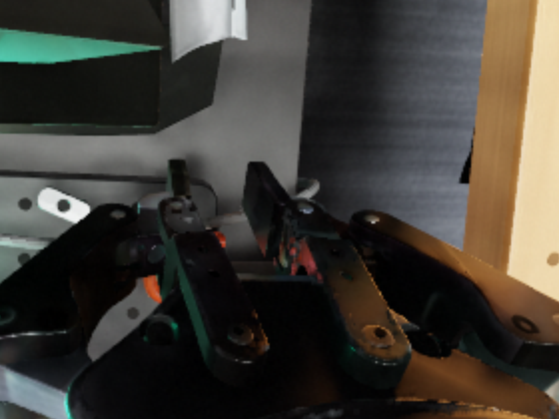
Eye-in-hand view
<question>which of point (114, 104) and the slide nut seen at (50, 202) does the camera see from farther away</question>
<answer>the slide nut seen at (50, 202)</answer>
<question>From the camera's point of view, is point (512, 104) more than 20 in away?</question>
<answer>no</answer>
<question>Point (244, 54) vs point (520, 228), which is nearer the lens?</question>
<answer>point (244, 54)</answer>
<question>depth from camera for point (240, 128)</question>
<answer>8.1 in</answer>
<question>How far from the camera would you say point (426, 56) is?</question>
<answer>49.8 in</answer>
